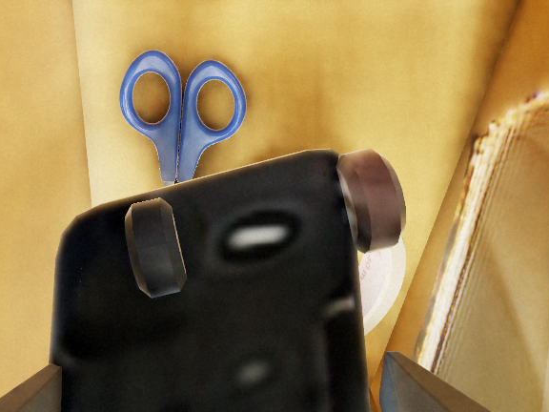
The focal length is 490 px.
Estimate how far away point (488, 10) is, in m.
0.195
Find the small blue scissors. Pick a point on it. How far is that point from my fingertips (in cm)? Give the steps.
Where the fingertips would meet: at (227, 375), depth ≈ 11.0 cm
Small blue scissors: at (193, 144), depth ≈ 21.3 cm
Ahead = object depth - fingertip depth = 21.3 - 11.0 = 10.3 cm
Right of the fingertips ≈ -1.1 cm
Down from the fingertips ≈ -6.5 cm
Straight-line distance = sqrt(ahead^2 + right^2 + down^2) = sqrt(10.3^2 + (-1.1)^2 + (-6.5)^2) = 12.2 cm
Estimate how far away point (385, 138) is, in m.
0.217
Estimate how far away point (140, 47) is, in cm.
20.4
